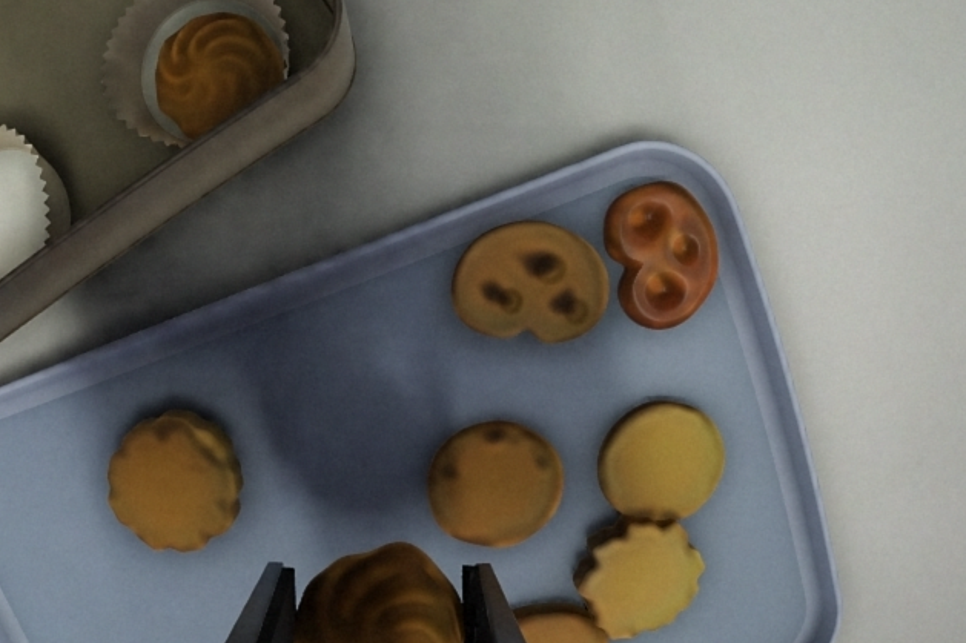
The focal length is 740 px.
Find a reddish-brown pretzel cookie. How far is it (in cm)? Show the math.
Position in the image: (668, 295)
Endpoints: (645, 184), (681, 323)
Size in pixels = sqrt((681 - 645)^2 + (323 - 184)^2) = 144 px
Real size ≈ 4.6 cm
Depth = focal length * real size / size in pixels = 740 * 4.6 / 144 = 23.6 cm
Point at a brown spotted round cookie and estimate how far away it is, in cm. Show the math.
Position in the image: (476, 487)
Endpoints: (427, 484), (563, 484)
Size in pixels = 563 - 427 = 136 px
Real size ≈ 4.4 cm
Depth = focal length * real size / size in pixels = 740 * 4.4 / 136 = 23.9 cm
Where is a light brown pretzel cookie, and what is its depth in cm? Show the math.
Position in the image: (516, 283)
Endpoints: (453, 272), (609, 288)
Size in pixels = sqrt((609 - 453)^2 + (288 - 272)^2) = 157 px
Real size ≈ 4.9 cm
Depth = focal length * real size / size in pixels = 740 * 4.9 / 157 = 23.1 cm
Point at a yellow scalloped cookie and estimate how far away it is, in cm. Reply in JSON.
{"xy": [656, 585], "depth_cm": 21.9}
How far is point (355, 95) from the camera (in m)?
0.240
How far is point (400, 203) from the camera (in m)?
0.240
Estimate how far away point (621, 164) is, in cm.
23.2
